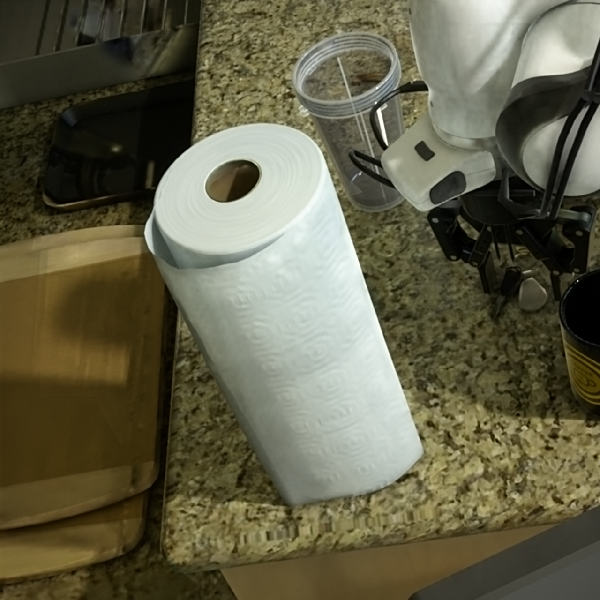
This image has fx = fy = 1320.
Q1. Depth check: is the point at column 417, row 168 in front of the wooden cutting board located at column 119, row 532 from the camera's point of view?
A1. Yes.

Q2. What's the camera depth reading for the white paper towel roll located at column 272, row 191 in mm? Number only.
A2. 942

Q3. How far is the wooden cutting board located at column 119, row 532 away from the point at column 417, row 168 in mm? Number only.
A3. 478

Q4. In terms of distance to the camera, which is greater: the point at column 51, row 1 or the point at column 390, row 376?
A4. point at column 51, row 1

Q5. Which has the lower depth value, the point at column 549, row 181 or the point at column 598, row 384?
A5. point at column 549, row 181

Q6. Check: the point at column 118, row 265 nearer than 3100 millimeters to camera?
A6. Yes.

Q7. Find the depth of the point at column 242, row 350. I need it in mm. Number only.
A7. 967

